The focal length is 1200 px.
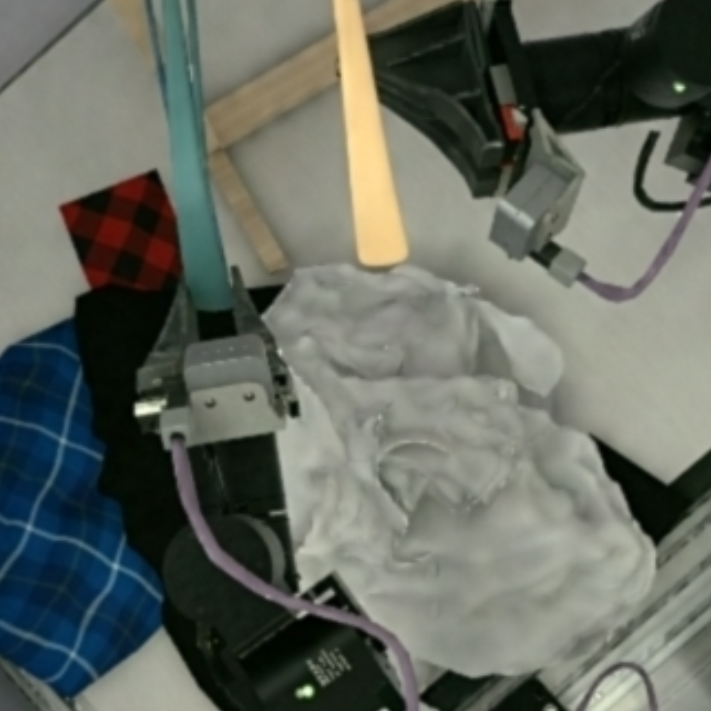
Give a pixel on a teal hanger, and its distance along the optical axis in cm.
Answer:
(189, 220), 71.3 cm

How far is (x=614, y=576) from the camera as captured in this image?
3.490 ft

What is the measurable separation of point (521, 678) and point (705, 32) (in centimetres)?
69.6

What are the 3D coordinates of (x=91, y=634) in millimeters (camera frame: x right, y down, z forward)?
(-248, 263, 1107)

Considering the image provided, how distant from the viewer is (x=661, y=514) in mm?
1126

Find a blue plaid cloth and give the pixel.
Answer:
(45,616)

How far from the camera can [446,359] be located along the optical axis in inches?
42.80

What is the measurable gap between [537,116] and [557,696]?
66.4 centimetres

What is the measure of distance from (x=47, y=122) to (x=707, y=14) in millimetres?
701

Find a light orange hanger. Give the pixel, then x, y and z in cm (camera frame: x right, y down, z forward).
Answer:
[386,233], at (1.7, -6.8, 68.2)

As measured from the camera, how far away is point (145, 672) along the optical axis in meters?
1.147

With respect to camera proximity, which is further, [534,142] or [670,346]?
[670,346]

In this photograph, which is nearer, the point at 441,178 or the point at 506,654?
the point at 506,654

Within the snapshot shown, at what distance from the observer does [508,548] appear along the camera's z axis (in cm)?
105.2

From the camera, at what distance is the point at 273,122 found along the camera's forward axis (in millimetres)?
1162

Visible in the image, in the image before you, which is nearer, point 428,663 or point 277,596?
point 277,596

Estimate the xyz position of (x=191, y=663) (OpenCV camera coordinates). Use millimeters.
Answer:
(-157, 296, 1132)

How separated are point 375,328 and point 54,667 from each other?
0.442 m

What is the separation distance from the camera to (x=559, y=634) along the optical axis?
1077 millimetres

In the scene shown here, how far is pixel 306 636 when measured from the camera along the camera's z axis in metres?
0.666
